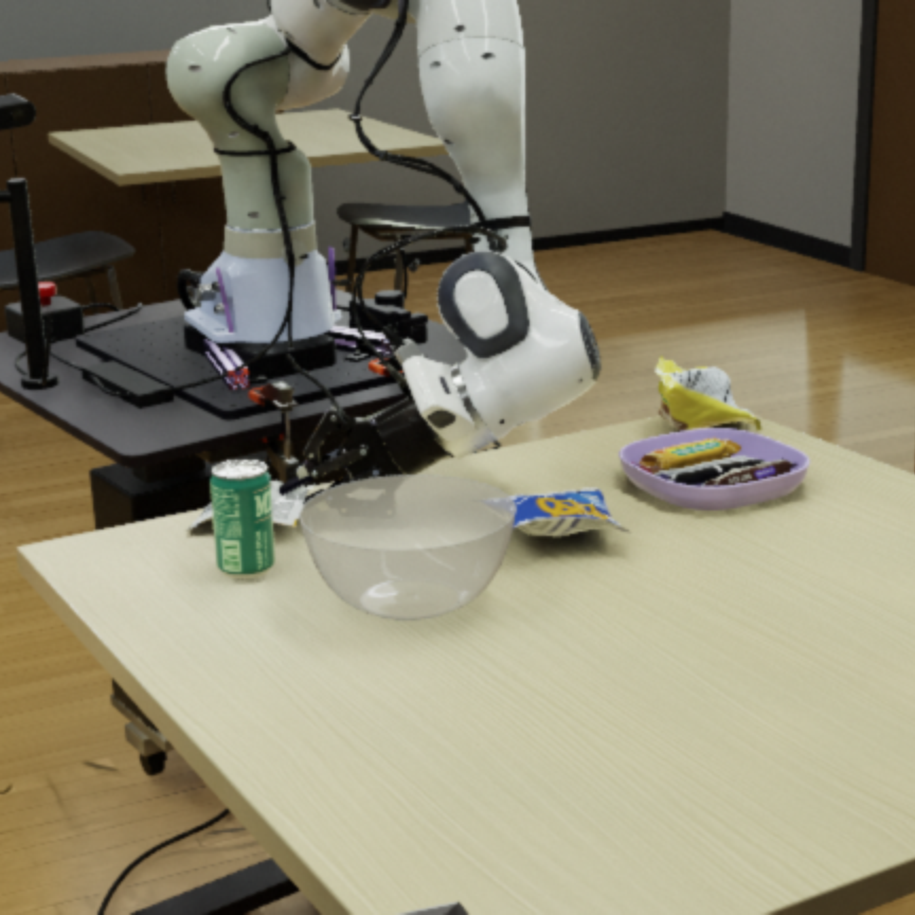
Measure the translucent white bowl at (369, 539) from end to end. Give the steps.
True size ≈ 18.0 cm
Opposite edges: (307, 547), (508, 547)
Size in the image = 508 − 307 = 201 px
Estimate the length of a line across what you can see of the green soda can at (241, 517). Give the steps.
True size ≈ 11.6 cm
Opposite edges: (238, 459), (246, 578)
Size in the image = √((246 − 238)² + (578 − 459)²) = 119 px
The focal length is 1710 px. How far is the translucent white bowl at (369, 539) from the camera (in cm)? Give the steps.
Depth = focal length × true size ÷ size in the image = 1710 × 18.0 ÷ 201 = 153.1 cm
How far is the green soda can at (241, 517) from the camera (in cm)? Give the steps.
Depth = focal length × true size ÷ size in the image = 1710 × 11.6 ÷ 119 = 166.7 cm
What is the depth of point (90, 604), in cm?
161.0
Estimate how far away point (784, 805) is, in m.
1.220
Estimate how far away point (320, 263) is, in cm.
220.4
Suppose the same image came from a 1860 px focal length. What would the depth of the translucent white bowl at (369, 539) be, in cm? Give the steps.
Depth = focal length × true size ÷ size in the image = 1860 × 18.0 ÷ 201 = 166.6 cm
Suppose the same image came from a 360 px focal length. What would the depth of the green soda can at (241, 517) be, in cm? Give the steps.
Depth = focal length × true size ÷ size in the image = 360 × 11.6 ÷ 119 = 35.1 cm
